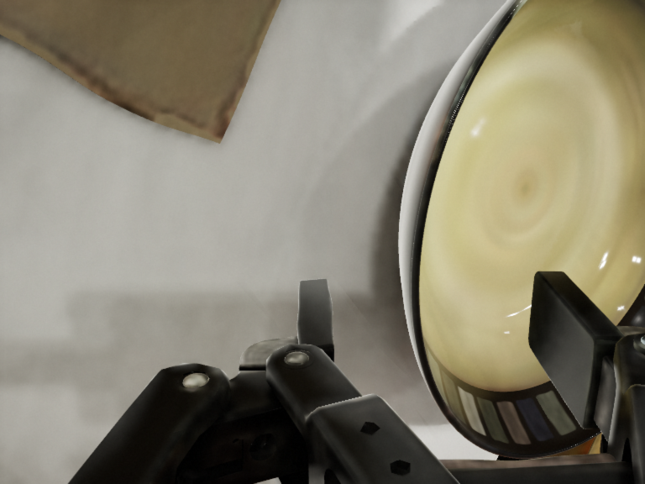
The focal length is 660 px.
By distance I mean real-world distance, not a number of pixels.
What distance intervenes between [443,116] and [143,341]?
0.403ft

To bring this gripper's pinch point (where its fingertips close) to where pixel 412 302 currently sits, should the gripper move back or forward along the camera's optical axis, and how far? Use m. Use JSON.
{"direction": "forward", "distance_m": 0.027}

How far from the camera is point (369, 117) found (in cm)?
24.8

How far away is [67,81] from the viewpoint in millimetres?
187

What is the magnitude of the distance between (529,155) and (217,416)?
0.21 metres

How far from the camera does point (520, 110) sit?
26.8cm

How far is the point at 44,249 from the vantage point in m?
0.20

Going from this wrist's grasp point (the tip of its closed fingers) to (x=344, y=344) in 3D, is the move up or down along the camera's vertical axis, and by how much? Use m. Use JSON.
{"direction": "down", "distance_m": 0.026}

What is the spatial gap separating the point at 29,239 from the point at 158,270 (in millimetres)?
42

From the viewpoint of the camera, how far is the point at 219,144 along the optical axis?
218mm

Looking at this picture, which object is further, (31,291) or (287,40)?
(287,40)

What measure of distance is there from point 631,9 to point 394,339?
0.544 feet

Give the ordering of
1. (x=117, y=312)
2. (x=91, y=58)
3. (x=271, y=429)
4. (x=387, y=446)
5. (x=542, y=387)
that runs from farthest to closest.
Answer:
1. (x=542, y=387)
2. (x=117, y=312)
3. (x=91, y=58)
4. (x=271, y=429)
5. (x=387, y=446)

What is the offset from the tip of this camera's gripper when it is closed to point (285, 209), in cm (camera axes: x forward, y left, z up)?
(6.6, 4.1, 2.8)

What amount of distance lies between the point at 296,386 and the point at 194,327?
125 mm

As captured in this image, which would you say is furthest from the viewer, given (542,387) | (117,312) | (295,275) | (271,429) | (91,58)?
(542,387)

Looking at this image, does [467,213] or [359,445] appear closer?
[359,445]

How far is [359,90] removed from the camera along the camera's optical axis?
0.24m

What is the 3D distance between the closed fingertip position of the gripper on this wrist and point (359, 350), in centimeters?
11.1

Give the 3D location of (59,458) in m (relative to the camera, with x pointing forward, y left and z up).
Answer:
(0.217, 0.087, -0.072)

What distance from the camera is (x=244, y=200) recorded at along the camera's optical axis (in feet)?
0.75

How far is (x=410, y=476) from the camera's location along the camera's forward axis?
85 mm

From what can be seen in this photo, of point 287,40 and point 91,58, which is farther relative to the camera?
point 287,40

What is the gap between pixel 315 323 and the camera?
0.14 metres

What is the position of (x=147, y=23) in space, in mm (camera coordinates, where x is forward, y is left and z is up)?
(192, 51, 64)

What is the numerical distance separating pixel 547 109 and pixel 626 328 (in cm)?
15.7

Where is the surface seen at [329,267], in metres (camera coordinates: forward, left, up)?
(0.257, -0.003, -0.010)
